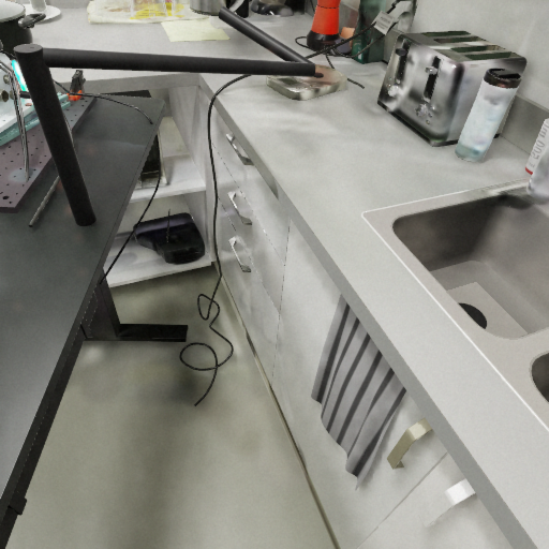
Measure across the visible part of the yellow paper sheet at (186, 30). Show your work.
Real size ≈ 21.4 cm
Edges: (165, 31), (222, 29)
Apparent size = √((222 − 165)² + (31 − 29)²) = 57 px
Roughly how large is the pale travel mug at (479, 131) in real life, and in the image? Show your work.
Real size ≈ 16.3 cm
Edges: (468, 161), (498, 87)
Apparent size = √((498 − 468)² + (161 − 87)²) = 80 px
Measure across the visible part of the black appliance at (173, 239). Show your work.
Real size ≈ 27.2 cm
Edges: (142, 246), (200, 233)
Apparent size = √((200 − 142)² + (246 − 233)²) = 59 px
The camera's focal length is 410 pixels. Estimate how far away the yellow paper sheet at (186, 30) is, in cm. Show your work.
Distance = focal length × real size ÷ apparent size = 410 × 21.4 ÷ 57 = 153.9 cm
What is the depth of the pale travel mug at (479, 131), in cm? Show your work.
Distance = focal length × real size ÷ apparent size = 410 × 16.3 ÷ 80 = 83.5 cm
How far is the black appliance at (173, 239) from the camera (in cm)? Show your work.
Distance = focal length × real size ÷ apparent size = 410 × 27.2 ÷ 59 = 189.0 cm
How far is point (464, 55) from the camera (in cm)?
90.5
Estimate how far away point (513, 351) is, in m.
0.562
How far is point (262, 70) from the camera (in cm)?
64.7
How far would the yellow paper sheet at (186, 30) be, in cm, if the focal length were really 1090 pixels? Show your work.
Distance = focal length × real size ÷ apparent size = 1090 × 21.4 ÷ 57 = 409.2 cm
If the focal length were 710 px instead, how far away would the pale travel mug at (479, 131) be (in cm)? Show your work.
Distance = focal length × real size ÷ apparent size = 710 × 16.3 ÷ 80 = 144.7 cm
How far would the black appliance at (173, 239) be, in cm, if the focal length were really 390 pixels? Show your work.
Distance = focal length × real size ÷ apparent size = 390 × 27.2 ÷ 59 = 179.8 cm
